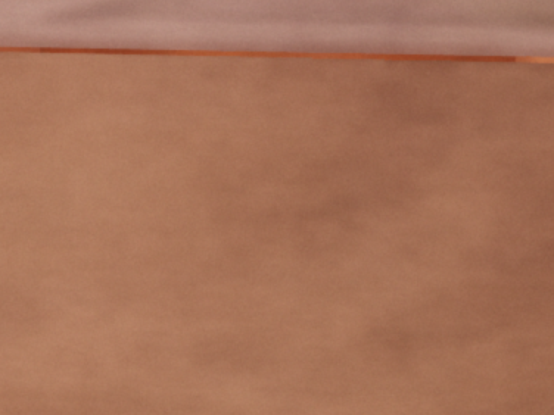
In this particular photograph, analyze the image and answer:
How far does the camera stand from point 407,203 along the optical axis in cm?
11.7

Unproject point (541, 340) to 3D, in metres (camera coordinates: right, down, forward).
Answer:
(0.031, 0.016, 0.125)

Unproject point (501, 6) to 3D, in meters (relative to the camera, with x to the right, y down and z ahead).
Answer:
(0.022, -0.020, 0.106)

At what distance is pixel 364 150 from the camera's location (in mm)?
114

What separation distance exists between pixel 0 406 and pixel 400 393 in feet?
0.165

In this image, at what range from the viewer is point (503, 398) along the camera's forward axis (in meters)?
0.129

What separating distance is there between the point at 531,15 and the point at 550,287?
1.28 inches

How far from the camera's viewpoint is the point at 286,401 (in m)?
0.130

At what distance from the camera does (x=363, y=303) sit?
12.3 cm

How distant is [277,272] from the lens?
0.121m

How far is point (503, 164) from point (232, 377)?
0.137ft

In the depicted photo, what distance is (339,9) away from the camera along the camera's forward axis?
106mm

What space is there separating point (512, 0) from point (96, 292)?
5.6 cm

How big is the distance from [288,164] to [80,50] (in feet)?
0.350

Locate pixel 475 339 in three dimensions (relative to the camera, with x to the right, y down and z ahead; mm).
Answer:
(23, 16, 125)

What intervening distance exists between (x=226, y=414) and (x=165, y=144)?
38 millimetres

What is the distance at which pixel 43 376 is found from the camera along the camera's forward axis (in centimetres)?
12.9

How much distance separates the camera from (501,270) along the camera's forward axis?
0.396 feet
